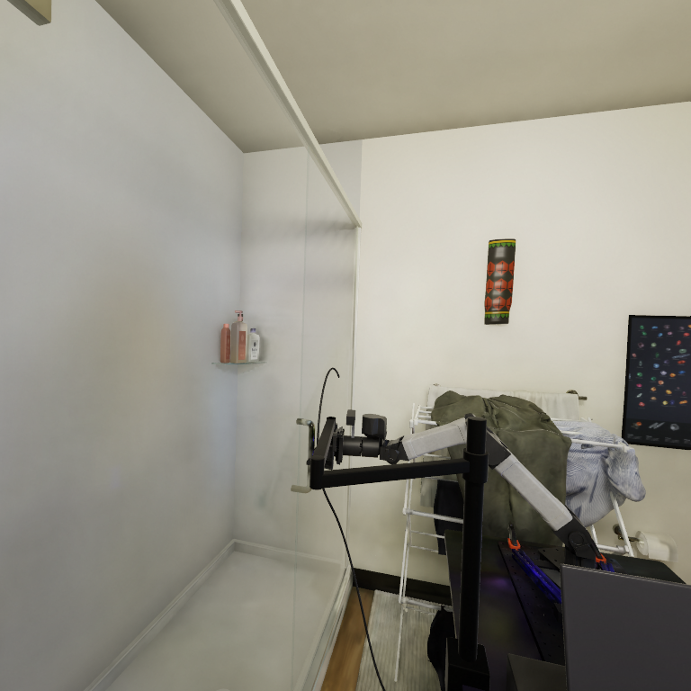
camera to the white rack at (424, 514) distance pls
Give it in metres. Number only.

1.25

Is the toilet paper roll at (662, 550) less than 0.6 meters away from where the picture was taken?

No

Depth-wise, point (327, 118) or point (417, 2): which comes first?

point (417, 2)

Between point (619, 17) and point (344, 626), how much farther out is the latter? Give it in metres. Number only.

0.47

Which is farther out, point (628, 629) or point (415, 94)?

point (415, 94)

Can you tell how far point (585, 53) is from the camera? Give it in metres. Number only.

1.21

